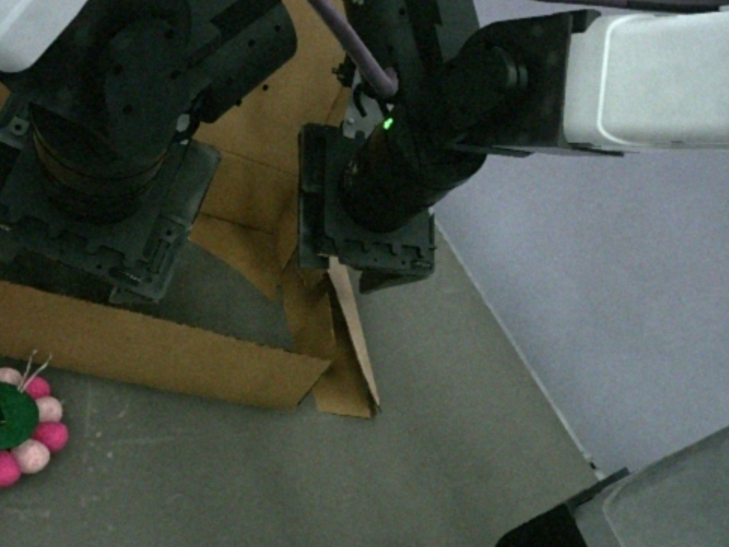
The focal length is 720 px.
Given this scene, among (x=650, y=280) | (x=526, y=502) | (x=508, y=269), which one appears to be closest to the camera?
(x=526, y=502)

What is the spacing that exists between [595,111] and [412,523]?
0.306m

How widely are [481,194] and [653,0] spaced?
1.819 feet

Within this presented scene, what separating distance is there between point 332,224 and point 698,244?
1.204 ft

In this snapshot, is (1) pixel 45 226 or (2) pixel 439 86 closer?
(2) pixel 439 86

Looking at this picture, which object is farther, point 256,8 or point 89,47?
point 256,8

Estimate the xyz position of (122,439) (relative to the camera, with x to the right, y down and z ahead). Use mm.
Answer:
(-140, 97, 420)

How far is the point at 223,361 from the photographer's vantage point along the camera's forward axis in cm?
44.9

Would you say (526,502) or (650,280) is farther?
(650,280)

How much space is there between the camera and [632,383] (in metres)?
0.683

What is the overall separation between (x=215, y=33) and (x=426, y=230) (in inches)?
8.96

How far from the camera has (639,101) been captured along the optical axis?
0.292 m

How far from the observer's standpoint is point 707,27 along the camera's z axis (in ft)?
0.902

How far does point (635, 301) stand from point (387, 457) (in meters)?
0.320

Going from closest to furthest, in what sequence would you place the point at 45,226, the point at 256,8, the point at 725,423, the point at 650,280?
1. the point at 256,8
2. the point at 45,226
3. the point at 725,423
4. the point at 650,280

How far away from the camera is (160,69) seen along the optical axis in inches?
10.06

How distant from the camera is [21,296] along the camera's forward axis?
0.390 meters

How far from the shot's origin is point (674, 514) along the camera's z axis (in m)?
0.290

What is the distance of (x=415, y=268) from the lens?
49.9 centimetres

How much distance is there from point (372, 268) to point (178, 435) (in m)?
0.164

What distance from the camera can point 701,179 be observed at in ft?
2.099

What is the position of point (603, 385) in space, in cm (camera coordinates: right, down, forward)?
(24.1, 11.3, 70.7)

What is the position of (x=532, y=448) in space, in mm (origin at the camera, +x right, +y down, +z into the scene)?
(144, 150, 603)
